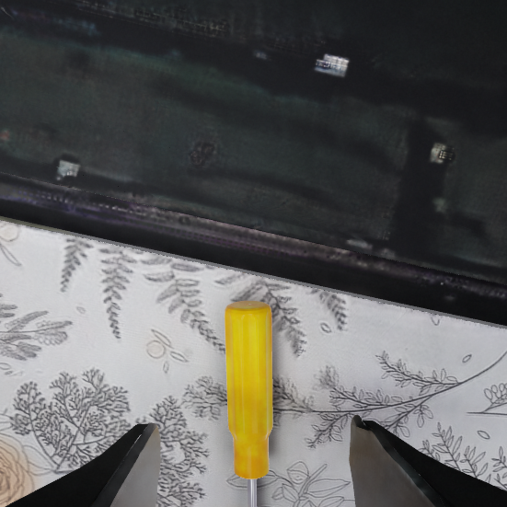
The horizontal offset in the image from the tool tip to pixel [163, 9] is 1.2 inches left.
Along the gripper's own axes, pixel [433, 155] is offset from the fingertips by 2.9 inches right, 3.8 inches up and 3.1 inches forward.
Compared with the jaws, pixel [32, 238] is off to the left.
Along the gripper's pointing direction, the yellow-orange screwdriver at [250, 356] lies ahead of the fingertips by 2.9 inches.
